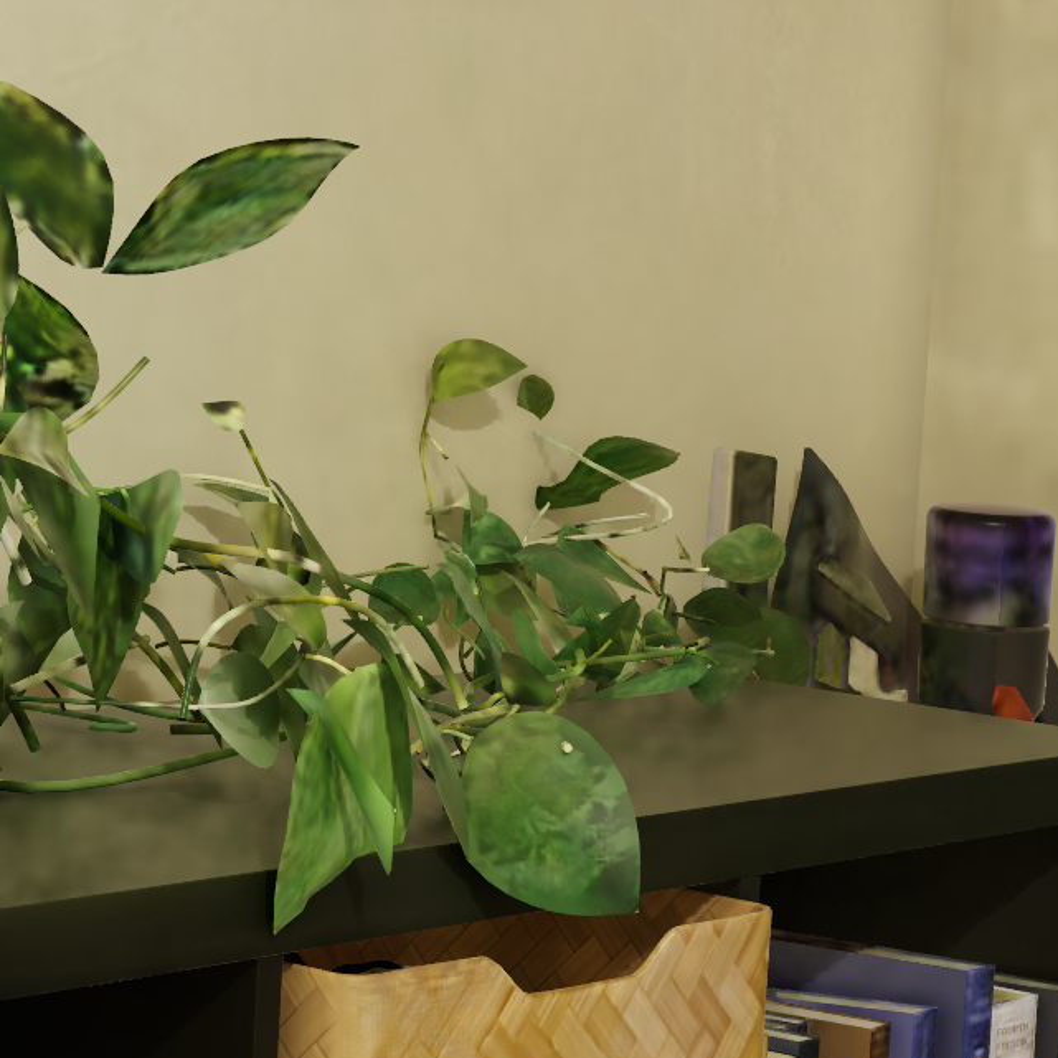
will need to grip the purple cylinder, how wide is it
0.3 ft

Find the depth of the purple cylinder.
The purple cylinder sits about 9.2 ft away.

